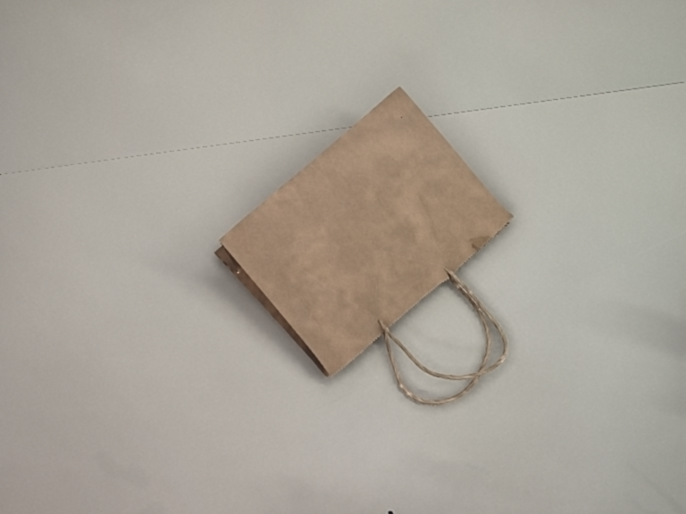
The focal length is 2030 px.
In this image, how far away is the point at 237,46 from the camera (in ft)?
5.937

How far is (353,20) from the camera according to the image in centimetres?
181.2

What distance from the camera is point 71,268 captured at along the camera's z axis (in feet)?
5.770

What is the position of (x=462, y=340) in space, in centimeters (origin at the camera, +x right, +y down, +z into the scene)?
(10.1, 7.1, 172.7)

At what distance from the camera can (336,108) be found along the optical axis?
5.872 feet

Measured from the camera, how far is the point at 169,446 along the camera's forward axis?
1712mm

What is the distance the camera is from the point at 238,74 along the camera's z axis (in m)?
1.802

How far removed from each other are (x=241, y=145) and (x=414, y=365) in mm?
250

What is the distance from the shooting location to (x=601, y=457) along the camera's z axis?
169.5 cm

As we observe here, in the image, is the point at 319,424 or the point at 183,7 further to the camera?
the point at 183,7

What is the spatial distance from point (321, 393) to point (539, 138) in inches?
11.59

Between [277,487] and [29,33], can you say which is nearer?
[277,487]

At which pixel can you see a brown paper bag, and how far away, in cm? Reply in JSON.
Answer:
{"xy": [345, 281], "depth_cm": 170.4}

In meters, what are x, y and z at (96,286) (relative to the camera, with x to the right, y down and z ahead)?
(-0.213, 0.025, 1.753)

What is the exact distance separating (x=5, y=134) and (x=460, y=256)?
41.7 cm

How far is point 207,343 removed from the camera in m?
1.735

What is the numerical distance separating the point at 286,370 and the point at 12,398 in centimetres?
23.4

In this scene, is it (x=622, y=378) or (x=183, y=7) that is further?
(x=183, y=7)
